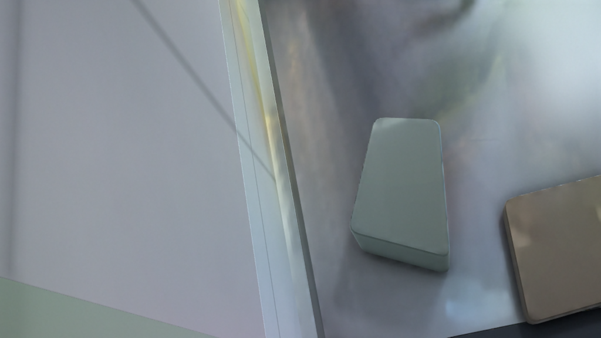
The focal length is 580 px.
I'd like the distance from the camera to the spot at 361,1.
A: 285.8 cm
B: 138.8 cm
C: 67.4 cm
C
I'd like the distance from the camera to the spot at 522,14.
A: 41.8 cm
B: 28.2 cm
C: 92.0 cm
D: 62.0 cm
D
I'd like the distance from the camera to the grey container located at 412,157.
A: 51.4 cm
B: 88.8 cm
A
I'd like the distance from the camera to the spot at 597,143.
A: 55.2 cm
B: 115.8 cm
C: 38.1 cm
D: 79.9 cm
A
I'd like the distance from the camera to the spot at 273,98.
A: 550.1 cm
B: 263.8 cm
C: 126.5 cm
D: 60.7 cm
D
